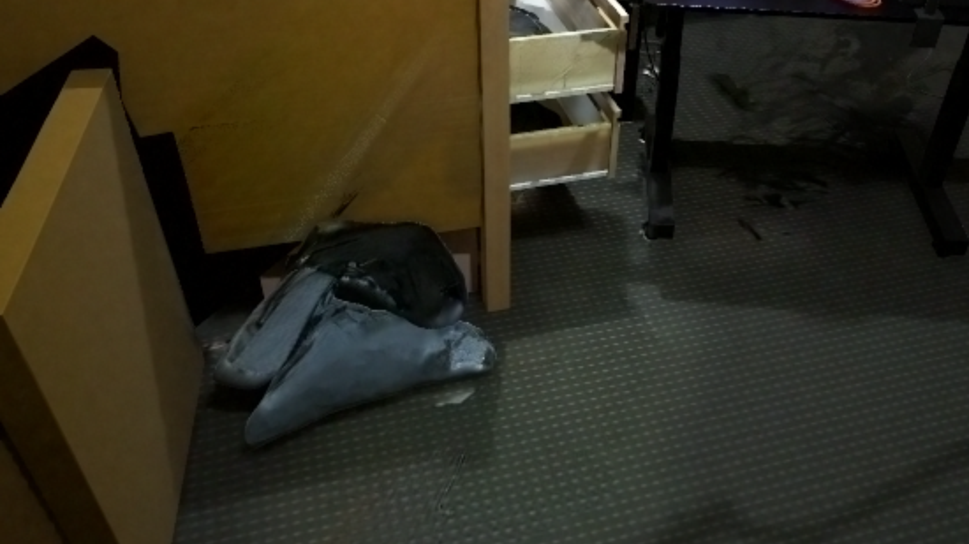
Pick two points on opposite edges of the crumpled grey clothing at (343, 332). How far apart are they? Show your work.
True size ≈ 30.6 cm
Edge pixels: (324, 272), (367, 402)
Size in pixels = √((367 - 324)² + (402 - 272)²) = 137 px
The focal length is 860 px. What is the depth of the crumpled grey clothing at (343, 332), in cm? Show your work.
Depth = focal length × true size / size in pixels = 860 × 30.6 / 137 = 192.1 cm
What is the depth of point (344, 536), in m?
1.72
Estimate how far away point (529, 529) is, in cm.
175.2
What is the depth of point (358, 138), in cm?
185.3
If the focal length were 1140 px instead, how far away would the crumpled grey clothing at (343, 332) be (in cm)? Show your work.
Depth = focal length × true size / size in pixels = 1140 × 30.6 / 137 = 254.6 cm
